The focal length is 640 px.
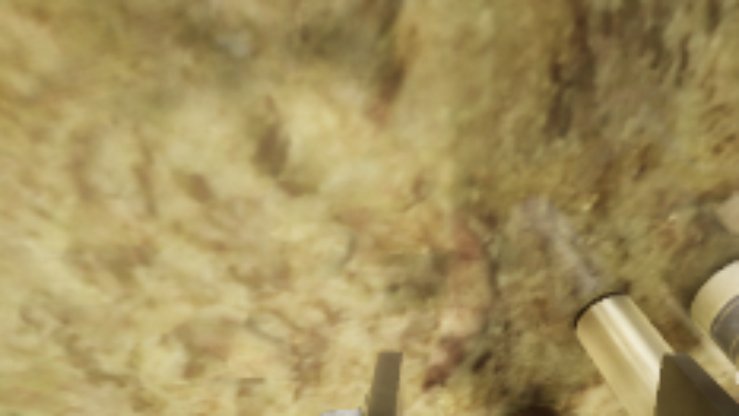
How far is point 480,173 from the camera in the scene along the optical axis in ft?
0.757

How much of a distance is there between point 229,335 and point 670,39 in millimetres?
189

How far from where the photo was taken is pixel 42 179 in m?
0.193

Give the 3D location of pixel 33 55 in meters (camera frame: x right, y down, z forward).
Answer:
(-0.084, -0.037, 0.175)

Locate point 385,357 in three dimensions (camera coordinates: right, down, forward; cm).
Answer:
(0.4, 3.7, 15.2)

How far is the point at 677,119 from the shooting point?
0.786 feet

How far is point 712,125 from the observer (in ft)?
0.806

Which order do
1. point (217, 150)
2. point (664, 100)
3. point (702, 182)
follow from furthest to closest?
1. point (702, 182)
2. point (664, 100)
3. point (217, 150)

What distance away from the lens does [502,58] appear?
0.208 metres

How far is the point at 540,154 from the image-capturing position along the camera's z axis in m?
0.233

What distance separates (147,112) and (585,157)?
151 millimetres

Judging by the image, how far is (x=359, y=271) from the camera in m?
0.243

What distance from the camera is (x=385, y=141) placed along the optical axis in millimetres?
214

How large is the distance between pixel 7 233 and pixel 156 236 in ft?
0.136

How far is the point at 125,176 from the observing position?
19.9 cm

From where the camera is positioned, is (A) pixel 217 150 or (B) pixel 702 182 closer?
(A) pixel 217 150

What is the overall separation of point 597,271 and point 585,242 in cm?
2.1

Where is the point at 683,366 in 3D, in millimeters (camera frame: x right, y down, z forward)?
(74, 38, 143)

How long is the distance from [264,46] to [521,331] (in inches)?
6.86

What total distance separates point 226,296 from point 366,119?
0.271 feet

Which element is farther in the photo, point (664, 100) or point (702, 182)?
point (702, 182)

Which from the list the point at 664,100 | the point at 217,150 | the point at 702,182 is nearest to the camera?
the point at 217,150
